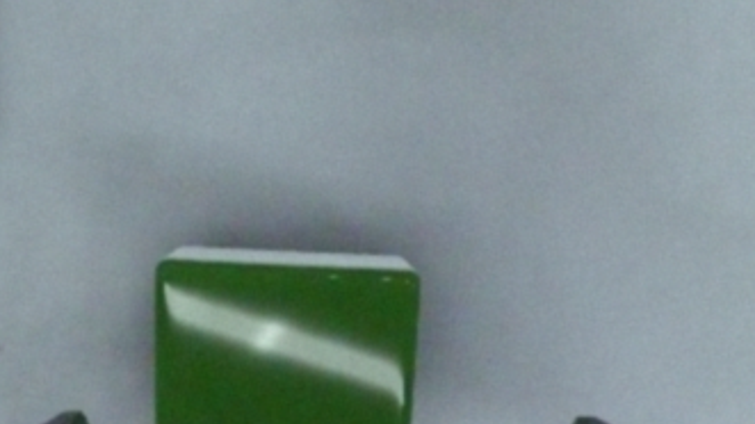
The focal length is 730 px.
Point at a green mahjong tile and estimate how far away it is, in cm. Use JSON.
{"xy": [240, 313], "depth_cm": 13.7}
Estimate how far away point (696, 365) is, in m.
0.171
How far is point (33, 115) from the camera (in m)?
0.159
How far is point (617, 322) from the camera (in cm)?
16.9
